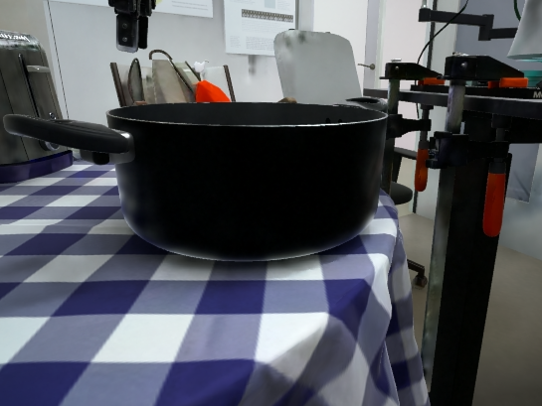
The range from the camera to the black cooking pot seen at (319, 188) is 298 mm.
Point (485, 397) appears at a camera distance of 1155 mm.
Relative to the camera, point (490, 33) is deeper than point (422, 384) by 552 mm.
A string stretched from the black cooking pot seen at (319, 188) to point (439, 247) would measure 272 mm.
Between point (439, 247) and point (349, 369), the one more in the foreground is point (349, 369).
